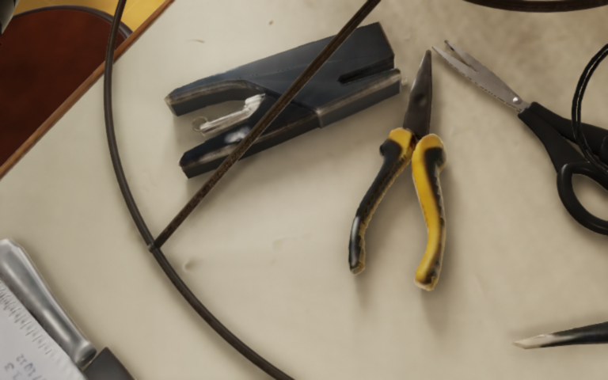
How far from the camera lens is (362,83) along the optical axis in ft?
1.334

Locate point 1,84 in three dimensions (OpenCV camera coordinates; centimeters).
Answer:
(-43.8, -15.3, 87.7)

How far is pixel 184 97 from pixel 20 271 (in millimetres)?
157

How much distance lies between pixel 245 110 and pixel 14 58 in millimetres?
629

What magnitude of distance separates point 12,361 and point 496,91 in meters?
0.352

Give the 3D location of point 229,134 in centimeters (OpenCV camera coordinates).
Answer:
(-5.0, -3.7, 40.8)

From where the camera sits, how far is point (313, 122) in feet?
1.353

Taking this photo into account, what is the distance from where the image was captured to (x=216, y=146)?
405 mm

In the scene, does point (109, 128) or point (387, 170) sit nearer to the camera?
point (387, 170)

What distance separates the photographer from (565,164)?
374 mm

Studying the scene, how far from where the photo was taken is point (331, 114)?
411mm

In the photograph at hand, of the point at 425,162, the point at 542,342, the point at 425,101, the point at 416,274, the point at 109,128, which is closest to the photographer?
the point at 542,342

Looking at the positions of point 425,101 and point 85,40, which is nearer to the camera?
point 425,101

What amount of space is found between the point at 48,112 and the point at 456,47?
24.23 inches

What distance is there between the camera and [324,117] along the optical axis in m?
0.410

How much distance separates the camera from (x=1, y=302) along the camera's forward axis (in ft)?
1.267

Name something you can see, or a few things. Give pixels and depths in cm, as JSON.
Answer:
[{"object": "black tweezers", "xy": [583, 336], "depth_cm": 30.4}, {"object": "table knife", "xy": [29, 290], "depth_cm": 38.2}, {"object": "black scissors", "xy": [571, 165], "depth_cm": 37.3}]

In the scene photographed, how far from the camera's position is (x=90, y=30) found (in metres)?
0.898
